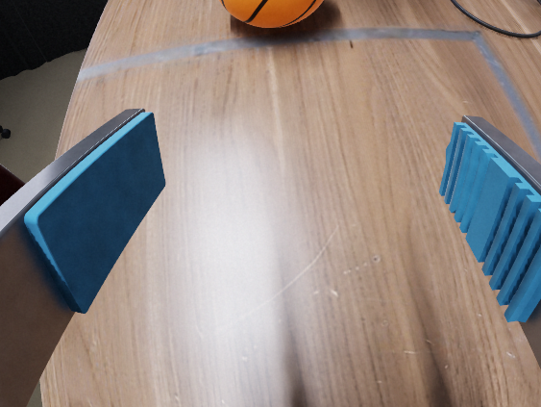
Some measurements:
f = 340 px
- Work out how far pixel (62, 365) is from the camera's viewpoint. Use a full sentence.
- From the viewpoint of this photo, pixel (62, 365) is 21.3 centimeters away.
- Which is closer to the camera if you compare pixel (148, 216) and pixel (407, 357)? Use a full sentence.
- Comparing how far pixel (148, 216) and pixel (407, 357) are from the camera, the nearer is pixel (407, 357).
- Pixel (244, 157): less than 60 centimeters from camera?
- Yes.
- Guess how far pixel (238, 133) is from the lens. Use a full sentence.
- From the viewpoint of this photo, pixel (238, 133) is 27.7 centimeters away.
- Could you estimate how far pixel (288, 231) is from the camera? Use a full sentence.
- In this image, the depth of pixel (288, 231) is roughly 24.2 centimeters.
